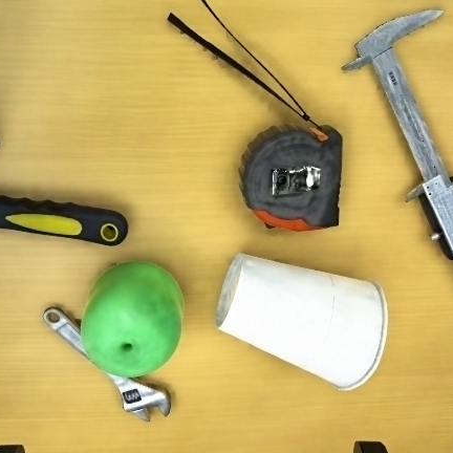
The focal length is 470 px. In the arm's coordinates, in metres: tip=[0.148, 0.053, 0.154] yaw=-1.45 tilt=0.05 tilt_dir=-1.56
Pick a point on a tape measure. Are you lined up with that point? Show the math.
Tape measure: at (278, 185)
Where the gripper would land: (185, 176)
Offset right in the picture ≈ 0.064 m
Offset up in the picture ≈ 0.004 m
Picture right, in the arm's axes = (cos(yaw), sin(yaw)) = (cos(-1.45), sin(-1.45)) = (0.121, -0.993)
Picture up, in the arm's axes = (-sin(yaw), cos(yaw)) = (0.993, 0.121)
Move = offset right × picture right + offset up × picture up = 0.064 × (0.121, -0.993) + 0.004 × (0.993, 0.121) = (0.012, -0.063) m
New position = tip + move = (0.148, 0.053) + (0.012, -0.063) = (0.160, -0.010) m
Length of the move = √(0.012² + (-0.063)²) = 0.064 m
Lined up (within 0.02 m)? 0.064 ≥ 0.02, so no
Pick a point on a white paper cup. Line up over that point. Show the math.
White paper cup: at (294, 306)
Where the gripper would land: (185, 176)
Offset right in the picture ≈ 0.075 m
Offset up in the picture ≈ -0.077 m
Picture right, in the arm's axes = (cos(yaw), sin(yaw)) = (cos(-1.45), sin(-1.45)) = (0.121, -0.993)
Picture up, in the arm's axes = (-sin(yaw), cos(yaw)) = (0.993, 0.121)
Move = offset right × picture right + offset up × picture up = 0.075 × (0.121, -0.993) + (-0.077) × (0.993, 0.121) = (-0.067, -0.084) m
New position = tip + move = (0.148, 0.053) + (-0.067, -0.084) = (0.081, -0.031) m
Length of the move = √((-0.067)² + (-0.084)²) = 0.107 m
Lined up to begin with (within 0.02 m)? 0.107 ≥ 0.02, so no
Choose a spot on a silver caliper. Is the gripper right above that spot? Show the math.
Silver caliper: at (438, 210)
Where the gripper would land: (185, 176)
Offset right in the picture ≈ 0.193 m
Offset up in the picture ≈ -0.024 m
Picture right, in the arm's axes = (cos(yaw), sin(yaw)) = (cos(-1.45), sin(-1.45)) = (0.121, -0.993)
Picture up, in the arm's axes = (-sin(yaw), cos(yaw)) = (0.993, 0.121)
Move = offset right × picture right + offset up × picture up = 0.193 × (0.121, -0.993) + (-0.024) × (0.993, 0.121) = (0.000, -0.195) m
New position = tip + move = (0.148, 0.053) + (0.000, -0.195) = (0.148, -0.142) m
Length of the move = √(0.000² + (-0.195)²) = 0.195 m
Lined up (within 0.02 m)? 0.195 ≥ 0.02, so no
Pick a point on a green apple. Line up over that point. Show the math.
Green apple: at (116, 323)
Where the gripper would land: (185, 176)
Offset right in the picture ≈ -0.050 m
Offset up in the picture ≈ -0.086 m
Picture right, in the arm's axes = (cos(yaw), sin(yaw)) = (cos(-1.45), sin(-1.45)) = (0.121, -0.993)
Picture up, in the arm's axes = (-sin(yaw), cos(yaw)) = (0.993, 0.121)
Move = offset right × picture right + offset up × picture up = -0.050 × (0.121, -0.993) + (-0.086) × (0.993, 0.121) = (-0.091, 0.039) m
New position = tip + move = (0.148, 0.053) + (-0.091, 0.039) = (0.057, 0.092) m
Length of the move = √((-0.091)² + 0.039²) = 0.099 m
Lined up to begin with (within 0.02 m)? 0.099 ≥ 0.02, so no
